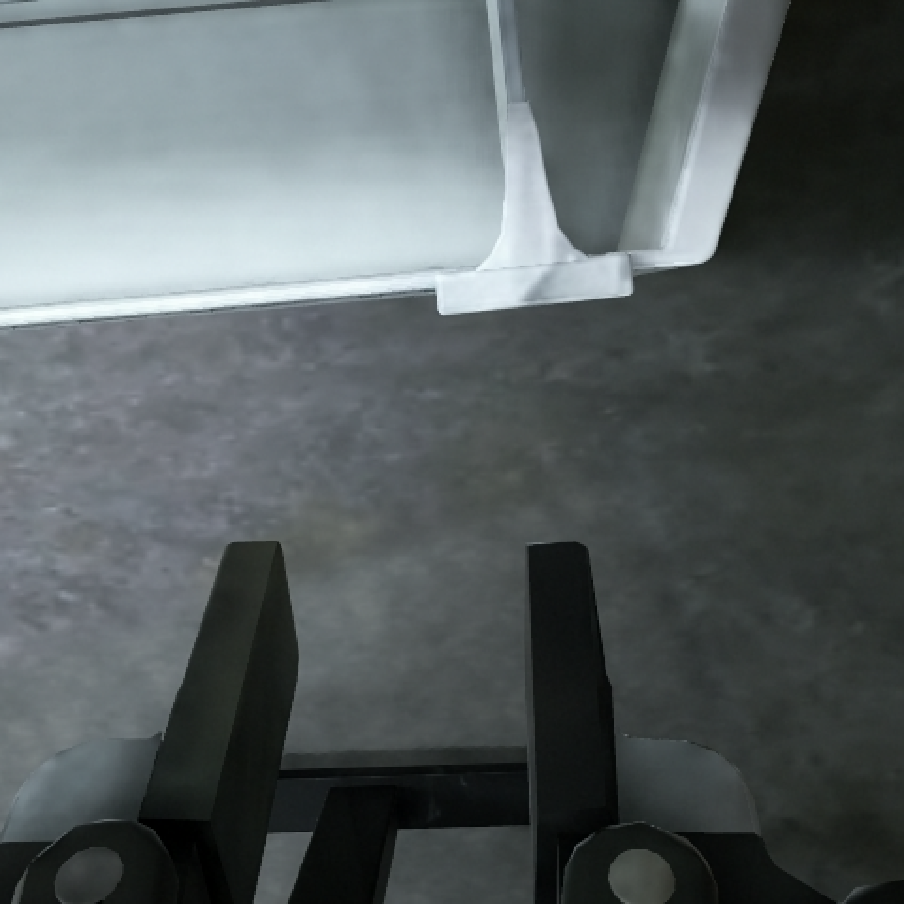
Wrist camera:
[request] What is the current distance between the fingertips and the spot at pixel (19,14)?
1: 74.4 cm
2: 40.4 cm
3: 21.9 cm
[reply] 3
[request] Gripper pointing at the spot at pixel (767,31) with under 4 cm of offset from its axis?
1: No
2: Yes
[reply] 1
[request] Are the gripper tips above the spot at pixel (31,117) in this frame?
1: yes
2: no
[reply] 2
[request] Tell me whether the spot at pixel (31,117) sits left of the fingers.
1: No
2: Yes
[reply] 2
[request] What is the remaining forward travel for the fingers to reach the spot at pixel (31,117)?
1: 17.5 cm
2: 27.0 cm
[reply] 1
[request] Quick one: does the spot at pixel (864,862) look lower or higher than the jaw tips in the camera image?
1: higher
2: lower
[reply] 2
